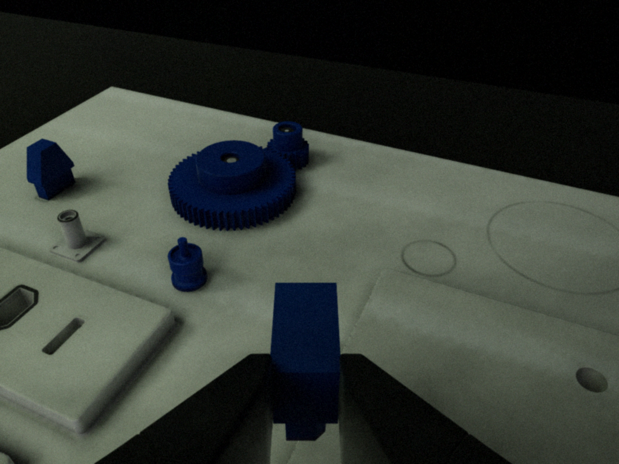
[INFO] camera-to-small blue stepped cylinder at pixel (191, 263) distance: 20.3 cm
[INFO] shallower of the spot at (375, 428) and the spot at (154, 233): the spot at (375, 428)
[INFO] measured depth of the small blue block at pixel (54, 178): 25.6 cm
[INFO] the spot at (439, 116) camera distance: 34.4 cm
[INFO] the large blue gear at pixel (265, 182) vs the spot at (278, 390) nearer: the spot at (278, 390)
